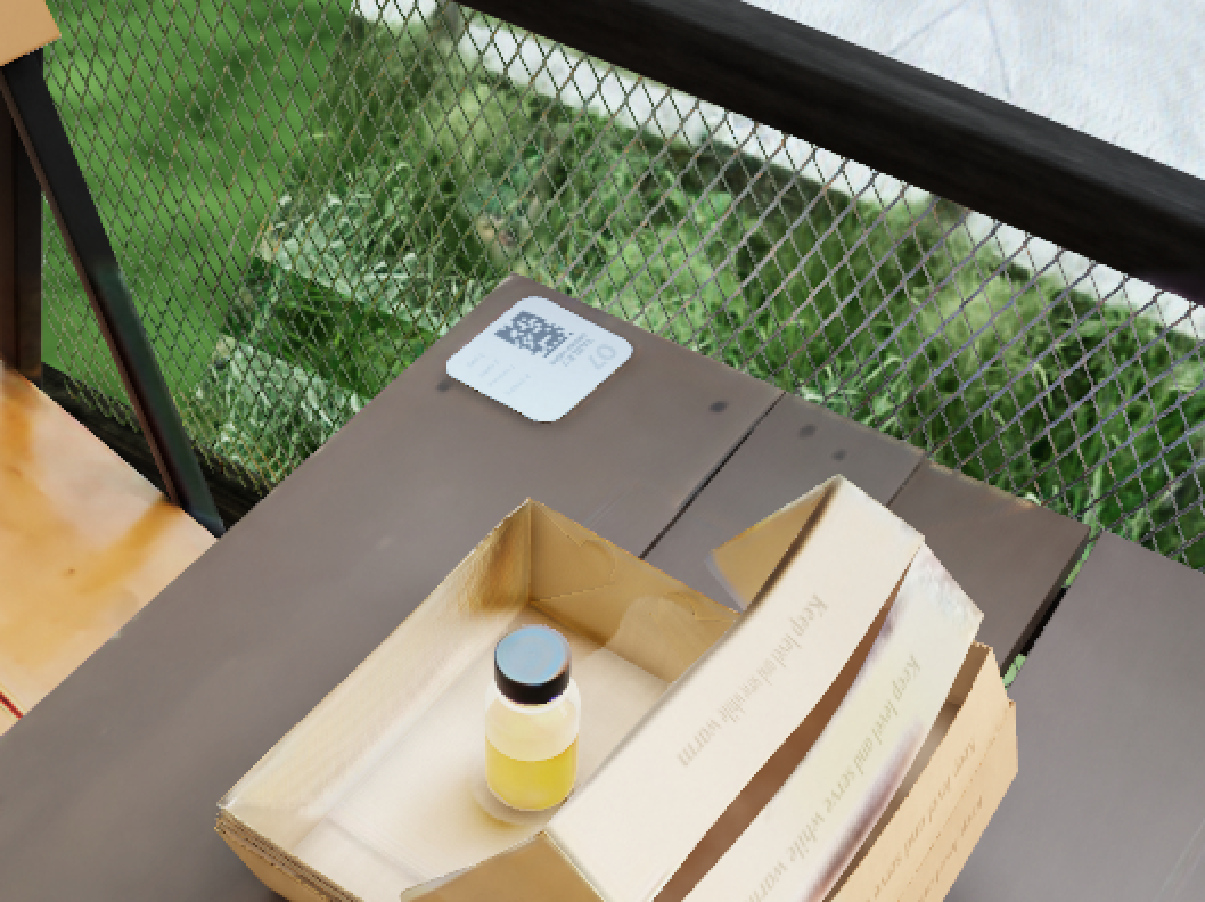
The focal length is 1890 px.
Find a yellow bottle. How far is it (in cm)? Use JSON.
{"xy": [543, 777], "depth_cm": 76.1}
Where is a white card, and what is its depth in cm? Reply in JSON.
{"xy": [520, 351], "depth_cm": 99.0}
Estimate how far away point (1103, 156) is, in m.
0.916
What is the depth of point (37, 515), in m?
1.223
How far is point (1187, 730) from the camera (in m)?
0.833
